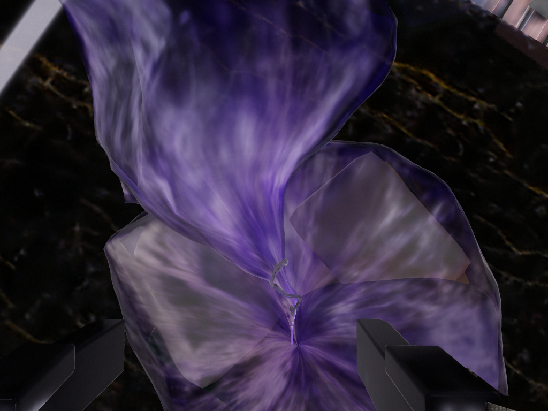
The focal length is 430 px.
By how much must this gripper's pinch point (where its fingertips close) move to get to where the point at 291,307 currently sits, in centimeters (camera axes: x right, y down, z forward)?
(1.9, 0.6, 8.0)

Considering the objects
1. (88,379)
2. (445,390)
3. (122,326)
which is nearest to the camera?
(445,390)

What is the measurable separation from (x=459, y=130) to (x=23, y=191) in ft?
1.091

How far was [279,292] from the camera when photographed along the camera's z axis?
0.676 feet

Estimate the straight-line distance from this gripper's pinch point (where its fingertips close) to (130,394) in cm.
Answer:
22.9

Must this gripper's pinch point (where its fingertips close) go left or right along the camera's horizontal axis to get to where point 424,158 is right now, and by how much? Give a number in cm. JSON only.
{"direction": "right", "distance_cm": 12.4}

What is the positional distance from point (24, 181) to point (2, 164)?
2.1cm

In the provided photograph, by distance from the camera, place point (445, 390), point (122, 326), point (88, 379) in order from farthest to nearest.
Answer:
point (122, 326) > point (88, 379) > point (445, 390)

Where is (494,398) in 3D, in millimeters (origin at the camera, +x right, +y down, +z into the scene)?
(37, 32, 71)

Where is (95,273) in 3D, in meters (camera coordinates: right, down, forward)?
(-0.133, 0.051, 0.319)

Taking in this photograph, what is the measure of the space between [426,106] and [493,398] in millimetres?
287

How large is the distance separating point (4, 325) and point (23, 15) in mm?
235

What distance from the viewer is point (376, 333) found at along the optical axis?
0.386 ft

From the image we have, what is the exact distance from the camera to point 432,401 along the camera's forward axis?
0.234 ft

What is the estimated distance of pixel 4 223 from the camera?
1.051ft

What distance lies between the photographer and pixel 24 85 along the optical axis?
0.324m

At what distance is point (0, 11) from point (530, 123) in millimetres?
413

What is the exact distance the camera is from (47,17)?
0.326 meters

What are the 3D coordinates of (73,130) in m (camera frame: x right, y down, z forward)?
(-0.152, -0.057, 0.323)

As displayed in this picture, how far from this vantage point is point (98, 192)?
322mm

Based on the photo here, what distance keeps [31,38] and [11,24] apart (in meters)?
0.019

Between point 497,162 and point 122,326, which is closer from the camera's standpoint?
point 122,326

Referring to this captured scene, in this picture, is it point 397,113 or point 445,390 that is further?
point 397,113

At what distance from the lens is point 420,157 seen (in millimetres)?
324

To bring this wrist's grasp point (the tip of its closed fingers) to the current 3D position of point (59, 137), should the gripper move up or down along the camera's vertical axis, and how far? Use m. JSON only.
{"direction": "up", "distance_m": 0.096}

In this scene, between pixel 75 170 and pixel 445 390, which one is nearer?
pixel 445 390

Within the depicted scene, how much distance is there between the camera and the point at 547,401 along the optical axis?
0.318 metres
